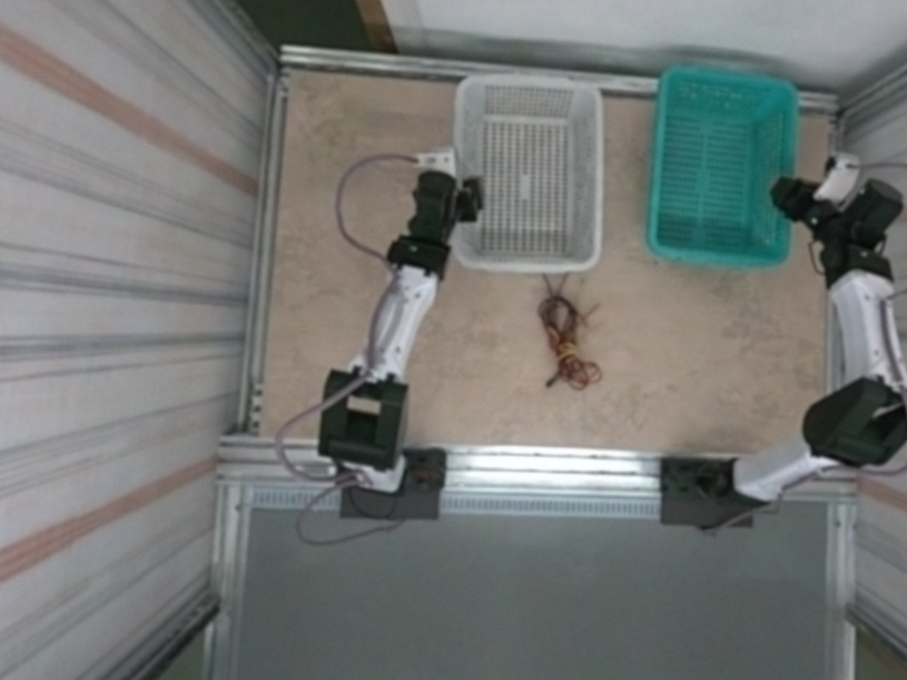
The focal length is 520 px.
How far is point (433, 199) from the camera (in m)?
0.72
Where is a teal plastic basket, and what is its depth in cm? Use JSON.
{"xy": [779, 250], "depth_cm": 95.9}
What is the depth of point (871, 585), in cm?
100.3
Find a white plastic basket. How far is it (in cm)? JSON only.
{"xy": [470, 256], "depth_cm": 95.0}
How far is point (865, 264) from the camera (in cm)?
75.2
